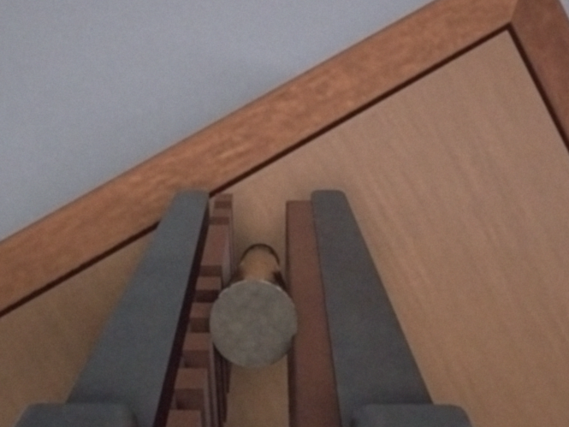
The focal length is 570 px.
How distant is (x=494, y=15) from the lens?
0.09 m

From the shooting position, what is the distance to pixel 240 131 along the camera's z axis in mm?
85

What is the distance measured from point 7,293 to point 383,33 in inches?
2.64

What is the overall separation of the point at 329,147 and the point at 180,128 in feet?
0.23

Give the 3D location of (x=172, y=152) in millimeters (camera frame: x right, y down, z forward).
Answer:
(-16, -9, 83)

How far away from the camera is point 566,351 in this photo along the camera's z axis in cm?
9.4

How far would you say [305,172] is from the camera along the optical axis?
87 millimetres

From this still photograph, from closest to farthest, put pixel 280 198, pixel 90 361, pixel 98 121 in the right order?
1. pixel 90 361
2. pixel 280 198
3. pixel 98 121

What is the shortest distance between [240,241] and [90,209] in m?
0.02

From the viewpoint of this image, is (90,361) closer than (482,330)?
Yes

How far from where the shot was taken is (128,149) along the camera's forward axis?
0.476ft

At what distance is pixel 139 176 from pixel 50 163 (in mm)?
70

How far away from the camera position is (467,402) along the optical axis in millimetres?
92

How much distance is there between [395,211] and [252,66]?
0.249ft

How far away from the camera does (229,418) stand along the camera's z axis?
0.282ft

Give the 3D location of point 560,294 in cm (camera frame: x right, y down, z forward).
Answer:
(4.4, 1.3, 9.4)

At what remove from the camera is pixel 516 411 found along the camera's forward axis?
93 mm

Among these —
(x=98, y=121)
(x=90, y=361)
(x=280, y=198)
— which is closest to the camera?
(x=90, y=361)

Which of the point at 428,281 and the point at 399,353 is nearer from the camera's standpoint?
the point at 399,353

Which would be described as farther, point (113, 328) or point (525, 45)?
point (525, 45)

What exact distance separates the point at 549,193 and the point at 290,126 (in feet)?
0.14

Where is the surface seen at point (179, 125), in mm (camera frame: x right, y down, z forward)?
(-27, -23, 147)

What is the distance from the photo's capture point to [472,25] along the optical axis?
9.0cm
